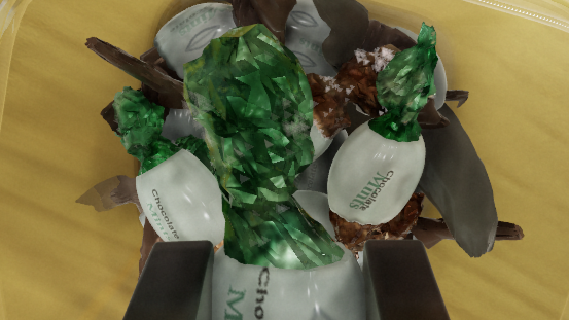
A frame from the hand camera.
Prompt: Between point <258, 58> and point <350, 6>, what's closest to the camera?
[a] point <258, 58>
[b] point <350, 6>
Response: a

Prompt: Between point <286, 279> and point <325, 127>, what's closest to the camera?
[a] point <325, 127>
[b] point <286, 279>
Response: b

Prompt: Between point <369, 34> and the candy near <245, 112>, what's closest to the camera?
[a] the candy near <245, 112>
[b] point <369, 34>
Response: a

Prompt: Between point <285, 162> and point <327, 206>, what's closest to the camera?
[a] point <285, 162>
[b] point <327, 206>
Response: a

